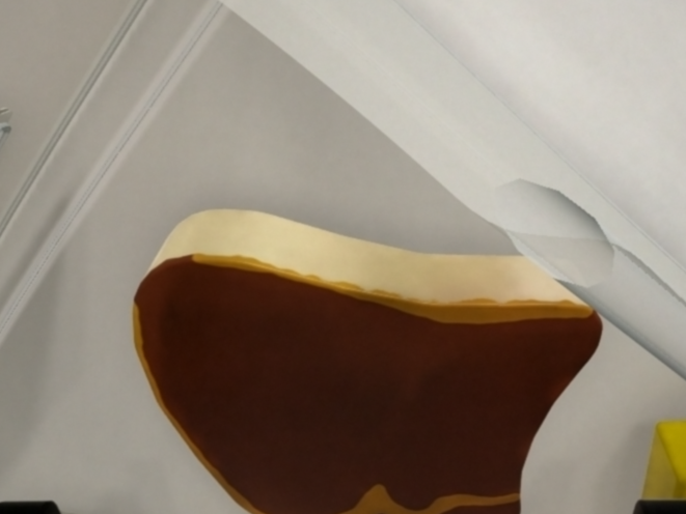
### How far into the scene is the toy steak seen at (432,374), counting from the camera?
[A] 5.4 inches
[B] 3.4 inches
[B]

### What's the z-distance of point (514,366) from the camera?
[A] 1.7 inches
[B] 3.3 inches
[C] 0.5 inches
[D] 0.9 inches
[B]

### Is point (522,327) nearer than 6 inches to the camera or not?
[A] Yes
[B] No
[A]

